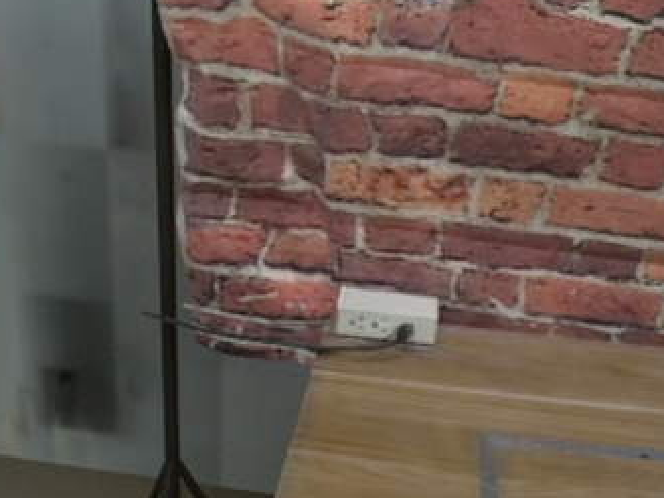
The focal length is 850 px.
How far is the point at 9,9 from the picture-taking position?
183.2 centimetres

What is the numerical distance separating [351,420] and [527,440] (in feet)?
0.679

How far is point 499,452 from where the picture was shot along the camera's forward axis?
0.953 meters

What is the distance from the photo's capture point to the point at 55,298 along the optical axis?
6.770ft

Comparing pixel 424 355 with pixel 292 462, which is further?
pixel 424 355

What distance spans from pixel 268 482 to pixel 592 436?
1316 millimetres

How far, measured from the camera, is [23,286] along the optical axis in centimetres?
206.5

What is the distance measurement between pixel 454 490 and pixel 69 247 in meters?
1.369

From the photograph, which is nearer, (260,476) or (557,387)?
(557,387)

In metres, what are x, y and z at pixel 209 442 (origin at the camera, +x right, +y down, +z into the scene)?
(-0.309, 0.489, 2.144)

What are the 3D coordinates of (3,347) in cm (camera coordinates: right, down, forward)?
(-81.6, 24.5, 213.6)

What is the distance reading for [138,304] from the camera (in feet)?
6.675

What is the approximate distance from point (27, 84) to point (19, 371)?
728 mm

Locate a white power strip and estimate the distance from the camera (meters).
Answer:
(385, 326), 1.160 meters

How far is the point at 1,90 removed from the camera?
189.8 cm

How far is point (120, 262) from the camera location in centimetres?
200.2

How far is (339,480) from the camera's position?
0.891 metres

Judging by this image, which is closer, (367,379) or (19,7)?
(367,379)
